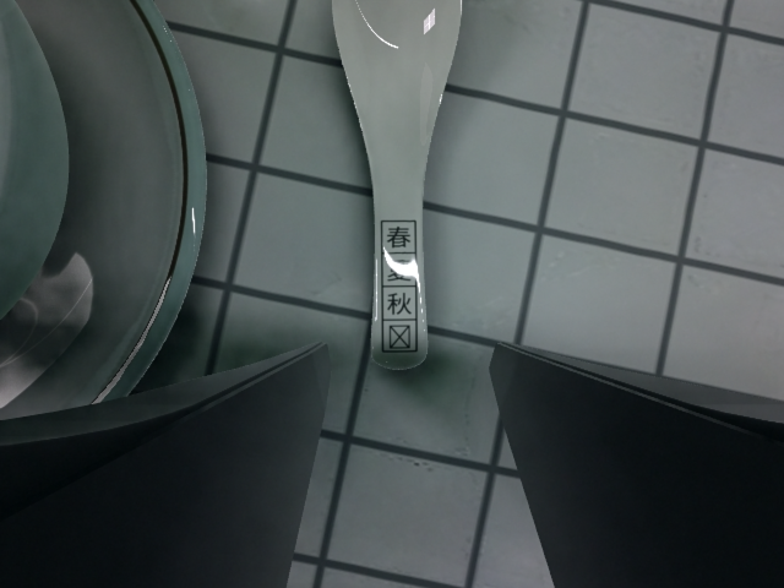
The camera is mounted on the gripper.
What's the approach distance from the fingertips to the white spoon at (x=392, y=67)?
1. 3.8 cm
2. 2.1 cm
3. 6.9 cm
3
fingertips—the spot at (x=776, y=41) distance?
1. 25.4 cm
2. 63.9 cm
3. 40.3 cm
4. 16.0 cm
4
Compared with the jaws, is the spot at (x=353, y=70) on the left or the right?
1. left
2. right
1
How far in the gripper's pointing direction does the spot at (x=168, y=232) lie beyond the fingertips?
1. 3.8 cm
2. 2.2 cm
2
